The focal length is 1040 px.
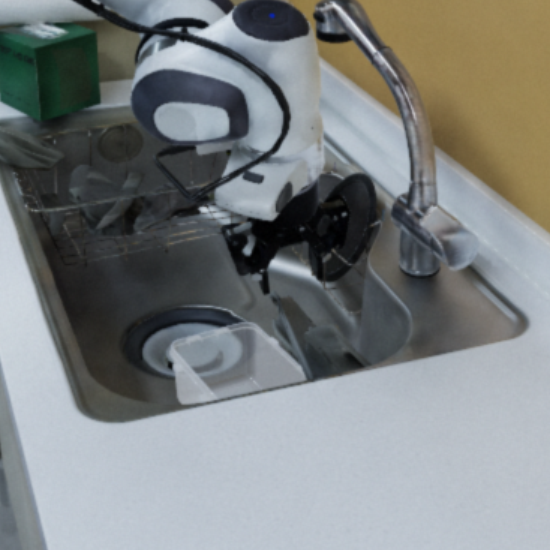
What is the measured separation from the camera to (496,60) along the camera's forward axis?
124.4 centimetres

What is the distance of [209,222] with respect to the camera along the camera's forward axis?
5.829 ft

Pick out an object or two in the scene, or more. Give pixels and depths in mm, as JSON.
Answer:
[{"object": "green tissue box", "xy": [65, 84], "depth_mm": 1659}, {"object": "grey rubber glove", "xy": [35, 158], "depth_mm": 1582}, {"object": "silver faucet lever handle", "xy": [462, 242], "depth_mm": 1150}]

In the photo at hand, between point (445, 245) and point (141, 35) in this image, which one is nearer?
point (141, 35)

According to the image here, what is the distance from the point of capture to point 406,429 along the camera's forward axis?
0.978 m

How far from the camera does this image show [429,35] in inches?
54.80

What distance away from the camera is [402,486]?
90.8 centimetres

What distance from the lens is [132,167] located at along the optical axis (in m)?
1.747

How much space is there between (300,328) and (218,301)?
12.50 inches

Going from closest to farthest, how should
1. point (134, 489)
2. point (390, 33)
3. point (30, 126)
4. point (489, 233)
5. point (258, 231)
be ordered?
point (134, 489) → point (258, 231) → point (489, 233) → point (390, 33) → point (30, 126)

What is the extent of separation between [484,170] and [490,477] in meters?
0.509

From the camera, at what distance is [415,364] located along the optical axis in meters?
1.071

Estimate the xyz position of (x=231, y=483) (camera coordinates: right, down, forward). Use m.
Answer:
(-0.037, 0.180, 0.912)

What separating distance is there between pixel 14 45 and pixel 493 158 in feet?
2.603

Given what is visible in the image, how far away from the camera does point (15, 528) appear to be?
208.6cm

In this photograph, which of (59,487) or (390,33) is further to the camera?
(390,33)

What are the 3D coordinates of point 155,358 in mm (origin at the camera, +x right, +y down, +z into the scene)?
(-167, 117, 1473)

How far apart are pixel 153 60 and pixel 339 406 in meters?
0.371
